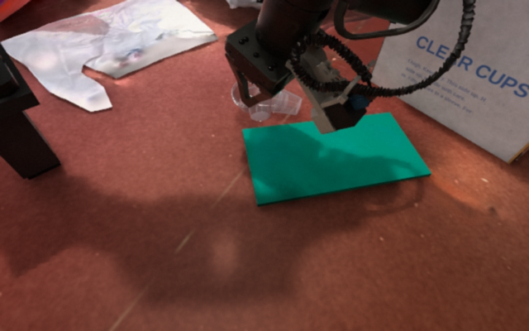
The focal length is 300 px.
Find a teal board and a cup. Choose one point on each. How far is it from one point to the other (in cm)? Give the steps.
Teal board: at (314, 160), depth ≈ 40.0 cm
Cup: at (290, 99), depth ≈ 43.9 cm
Difference in the image plane ≈ 9.5 cm
Depth difference = 43.9 − 40.0 = 3.9 cm
Straight-line distance = √(difference in the image plane² + depth difference²) = √(9.5² + 3.9²) = 10.3 cm
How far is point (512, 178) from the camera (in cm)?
40.7
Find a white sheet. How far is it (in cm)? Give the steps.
Pixel: (49, 57)
Edge pixels: (39, 80), (199, 19)
Apparent size = √((199 − 39)² + (80 − 19)²) = 171 px
Actual size ≈ 31.8 cm
Distance = focal length × actual size ÷ apparent size = 300 × 31.8 ÷ 171 = 55.8 cm
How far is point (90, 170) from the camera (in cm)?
37.8
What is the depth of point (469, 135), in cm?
44.5
